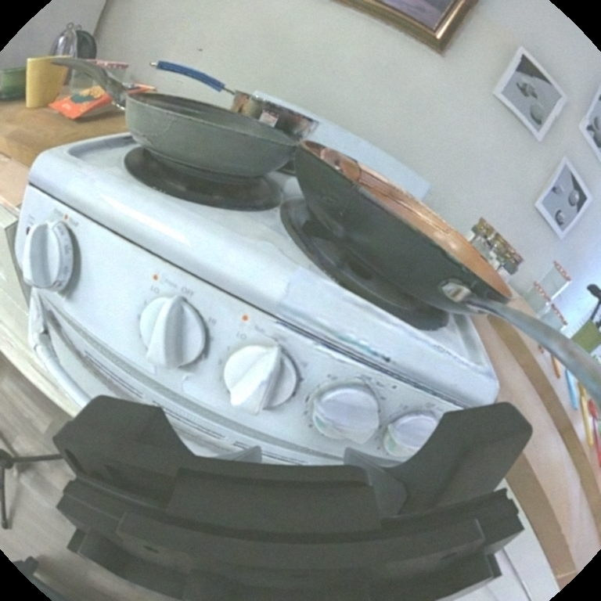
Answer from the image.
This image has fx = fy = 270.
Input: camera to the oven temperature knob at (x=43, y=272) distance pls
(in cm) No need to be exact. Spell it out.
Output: Fourteen centimetres
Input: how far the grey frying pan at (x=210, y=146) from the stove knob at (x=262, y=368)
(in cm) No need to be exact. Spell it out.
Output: Seventeen centimetres
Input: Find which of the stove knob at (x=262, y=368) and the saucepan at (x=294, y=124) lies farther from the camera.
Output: The saucepan
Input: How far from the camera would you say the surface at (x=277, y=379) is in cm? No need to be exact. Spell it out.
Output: Seventeen centimetres
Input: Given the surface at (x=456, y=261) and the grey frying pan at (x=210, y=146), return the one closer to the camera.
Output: The surface at (x=456, y=261)
